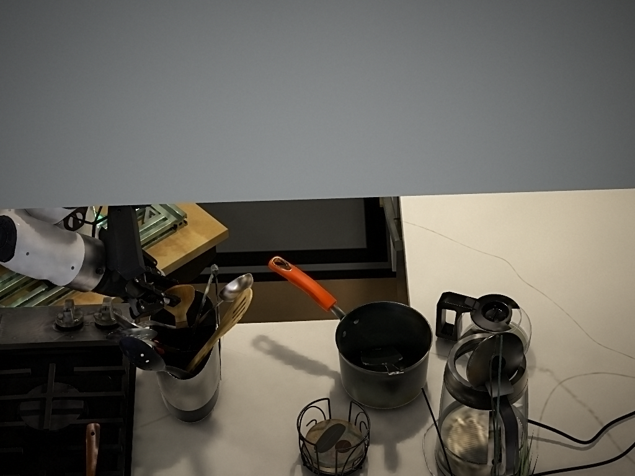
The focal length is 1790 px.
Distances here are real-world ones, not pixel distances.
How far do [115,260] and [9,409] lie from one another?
0.524m

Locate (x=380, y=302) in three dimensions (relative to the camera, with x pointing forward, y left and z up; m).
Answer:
(3.144, -0.111, -0.113)

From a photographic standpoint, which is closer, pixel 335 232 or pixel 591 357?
pixel 591 357

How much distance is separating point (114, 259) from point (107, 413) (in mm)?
466

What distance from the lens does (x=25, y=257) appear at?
2697mm

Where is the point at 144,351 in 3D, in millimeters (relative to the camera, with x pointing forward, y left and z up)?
(2823, 273, -179)

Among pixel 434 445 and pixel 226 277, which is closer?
pixel 434 445

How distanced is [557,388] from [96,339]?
831 millimetres

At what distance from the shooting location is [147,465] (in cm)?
303.8

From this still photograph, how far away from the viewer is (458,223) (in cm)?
344.1

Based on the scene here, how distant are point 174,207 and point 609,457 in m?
1.152

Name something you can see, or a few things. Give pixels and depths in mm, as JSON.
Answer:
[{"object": "wire coaster holder", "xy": [356, 445], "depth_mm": 2951}, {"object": "metal utensil", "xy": [191, 336], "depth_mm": 3096}, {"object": "stove grate", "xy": [49, 399], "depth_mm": 3106}, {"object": "stove knob", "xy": [69, 310], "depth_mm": 3247}, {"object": "saucepan", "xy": [358, 335], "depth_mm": 3174}]

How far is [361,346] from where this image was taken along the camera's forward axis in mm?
3195

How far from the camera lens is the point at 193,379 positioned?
2997 millimetres

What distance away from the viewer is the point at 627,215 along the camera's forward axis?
3444 mm

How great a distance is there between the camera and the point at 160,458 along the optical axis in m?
3.047

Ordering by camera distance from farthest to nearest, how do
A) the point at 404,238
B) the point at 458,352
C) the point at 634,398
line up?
the point at 404,238, the point at 634,398, the point at 458,352

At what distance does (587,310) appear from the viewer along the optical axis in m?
3.269
